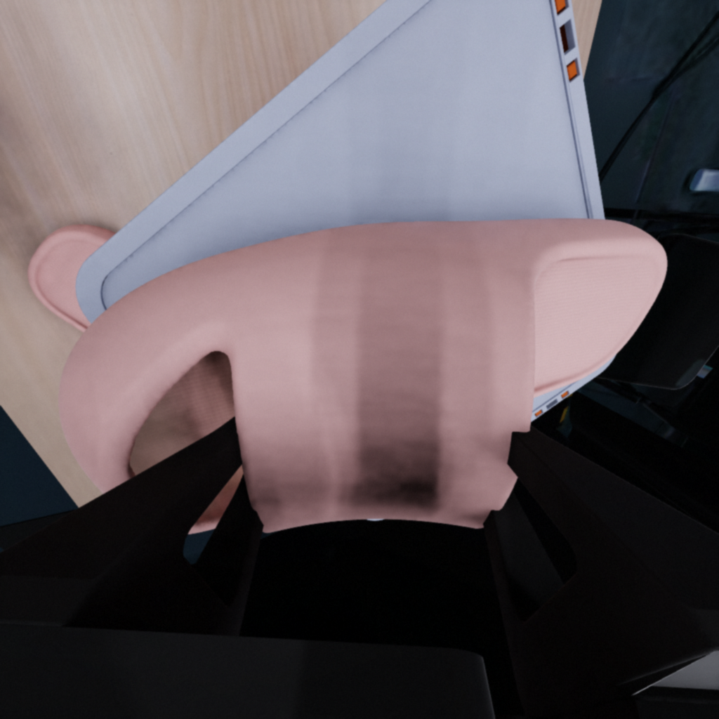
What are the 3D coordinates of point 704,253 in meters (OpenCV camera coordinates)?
(0.738, -0.227, 0.659)

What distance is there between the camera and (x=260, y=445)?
0.081 metres

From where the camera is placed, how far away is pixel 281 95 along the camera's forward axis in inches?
4.56

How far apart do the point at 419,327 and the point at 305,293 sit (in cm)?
3.1

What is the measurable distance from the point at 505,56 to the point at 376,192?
75mm

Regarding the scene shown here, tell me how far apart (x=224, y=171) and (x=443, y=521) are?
6.01 inches

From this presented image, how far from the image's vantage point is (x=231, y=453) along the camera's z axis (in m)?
0.077

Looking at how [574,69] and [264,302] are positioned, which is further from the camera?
[574,69]

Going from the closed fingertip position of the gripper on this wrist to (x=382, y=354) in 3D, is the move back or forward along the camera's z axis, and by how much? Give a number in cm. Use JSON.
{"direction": "back", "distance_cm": 3.7}

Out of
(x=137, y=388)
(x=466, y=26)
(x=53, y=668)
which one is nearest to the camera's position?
(x=53, y=668)

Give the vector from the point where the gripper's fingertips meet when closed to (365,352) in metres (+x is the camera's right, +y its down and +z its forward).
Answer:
(-0.003, -0.017, -0.037)

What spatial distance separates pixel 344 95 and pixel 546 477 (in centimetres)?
14.8

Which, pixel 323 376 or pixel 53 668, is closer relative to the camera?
pixel 53 668

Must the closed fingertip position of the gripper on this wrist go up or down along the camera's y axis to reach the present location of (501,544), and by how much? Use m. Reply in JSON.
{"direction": "down", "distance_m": 0.036}

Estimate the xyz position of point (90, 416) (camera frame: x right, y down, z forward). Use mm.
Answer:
(-67, 14, 77)

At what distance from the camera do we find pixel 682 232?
2.858 ft

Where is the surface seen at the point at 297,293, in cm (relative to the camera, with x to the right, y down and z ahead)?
(-1.6, -1.7, 8.0)

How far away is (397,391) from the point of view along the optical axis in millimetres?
78

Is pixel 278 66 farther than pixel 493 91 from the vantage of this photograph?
Yes

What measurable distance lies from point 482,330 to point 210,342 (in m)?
0.069

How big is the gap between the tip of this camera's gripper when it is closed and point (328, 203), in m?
0.090

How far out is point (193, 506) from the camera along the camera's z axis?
0.206 ft

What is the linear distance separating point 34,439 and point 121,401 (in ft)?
1.269

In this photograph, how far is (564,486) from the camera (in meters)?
0.057

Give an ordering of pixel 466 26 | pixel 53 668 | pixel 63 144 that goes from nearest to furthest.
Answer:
pixel 53 668 < pixel 466 26 < pixel 63 144

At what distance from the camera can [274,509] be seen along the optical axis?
95 millimetres

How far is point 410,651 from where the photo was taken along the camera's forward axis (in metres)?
0.036
